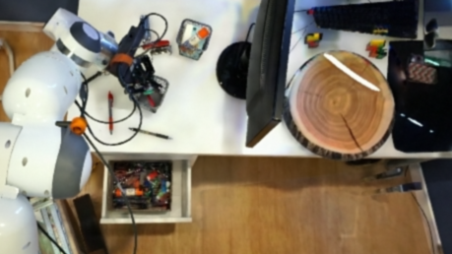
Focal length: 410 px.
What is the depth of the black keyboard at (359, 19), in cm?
154.9
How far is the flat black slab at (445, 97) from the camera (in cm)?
153.0
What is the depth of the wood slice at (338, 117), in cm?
137.5
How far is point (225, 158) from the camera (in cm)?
202.2
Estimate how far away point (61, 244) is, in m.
1.08
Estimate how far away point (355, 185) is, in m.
2.06
